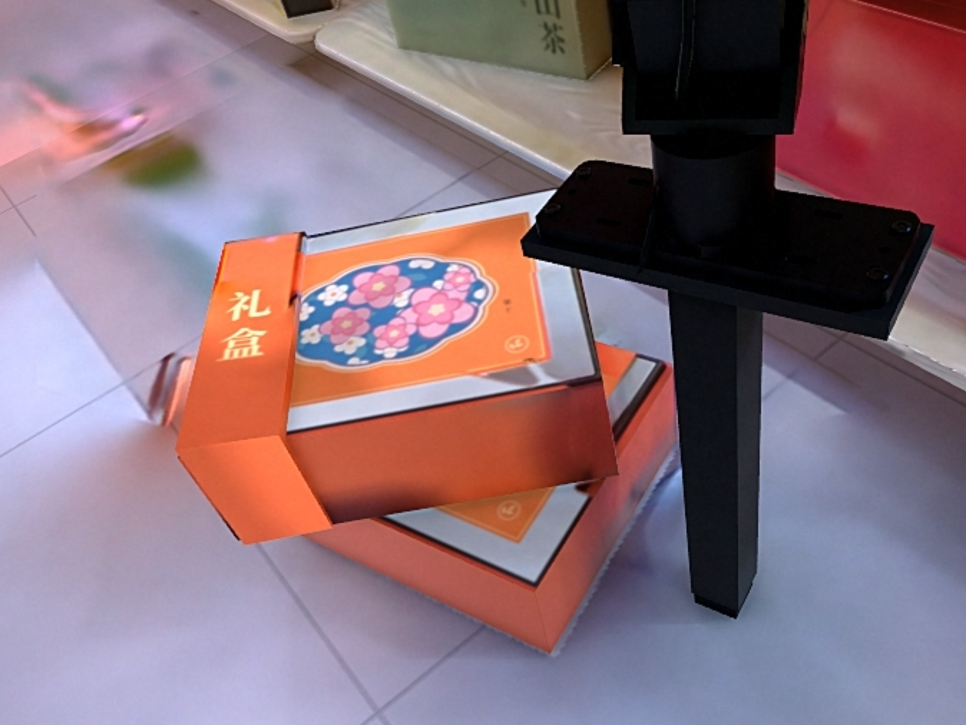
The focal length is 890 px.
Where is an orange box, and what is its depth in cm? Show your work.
Position in the image: (321, 358)
Endpoints: (186, 403), (591, 326)
Apparent size = sqrt((591 - 186)^2 + (403 - 326)^2) = 412 px
Actual size ≈ 32.9 cm
Distance = focal length * actual size / apparent size = 890 * 32.9 / 412 = 71.1 cm
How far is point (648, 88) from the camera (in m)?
0.454
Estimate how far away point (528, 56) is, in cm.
121.9
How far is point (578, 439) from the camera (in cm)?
70.6
